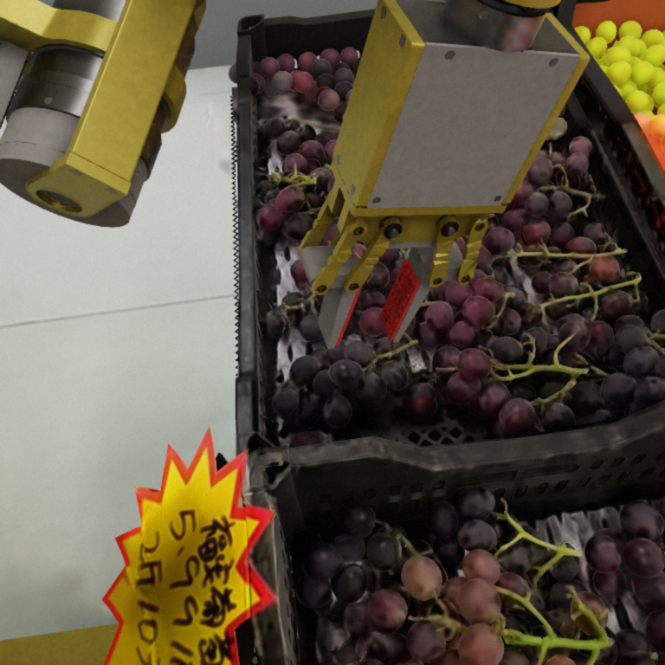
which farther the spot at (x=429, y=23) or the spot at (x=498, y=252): the spot at (x=498, y=252)
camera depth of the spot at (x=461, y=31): 299 mm
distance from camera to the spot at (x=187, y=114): 2004 mm
